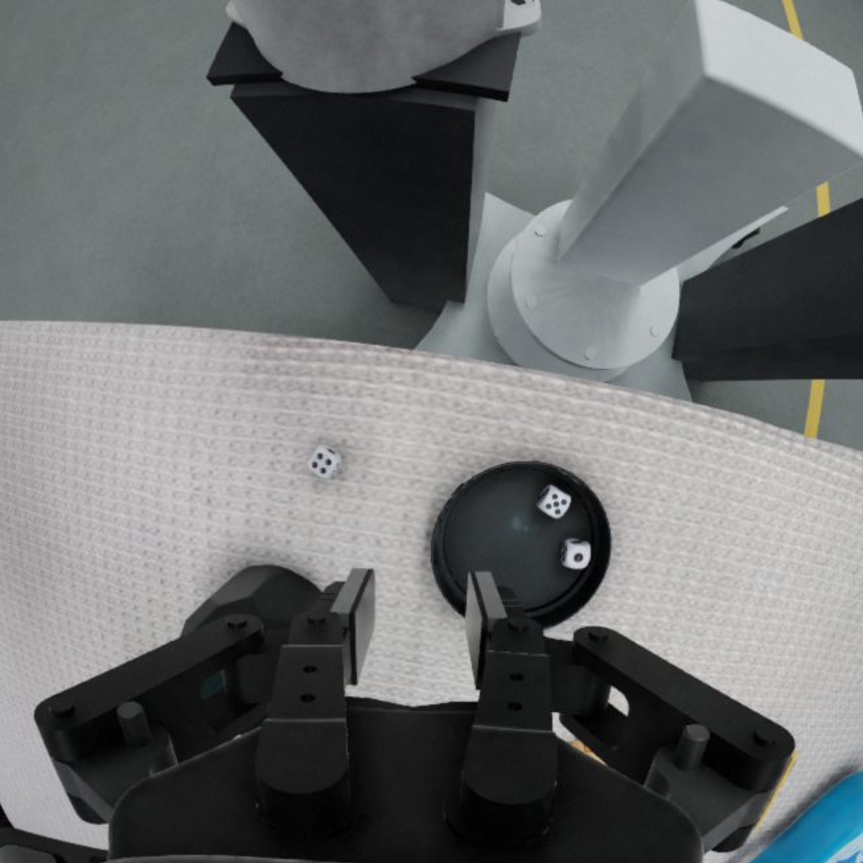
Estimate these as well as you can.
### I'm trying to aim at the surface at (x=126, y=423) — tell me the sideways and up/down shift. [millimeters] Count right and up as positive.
(-166, 55)

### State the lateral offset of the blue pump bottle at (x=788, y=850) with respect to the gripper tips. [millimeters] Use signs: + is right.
293

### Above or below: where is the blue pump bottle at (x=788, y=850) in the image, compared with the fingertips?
below

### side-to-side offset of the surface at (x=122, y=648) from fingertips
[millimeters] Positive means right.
-196

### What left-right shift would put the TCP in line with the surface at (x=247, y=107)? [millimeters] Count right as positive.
-104

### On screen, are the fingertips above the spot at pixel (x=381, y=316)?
no

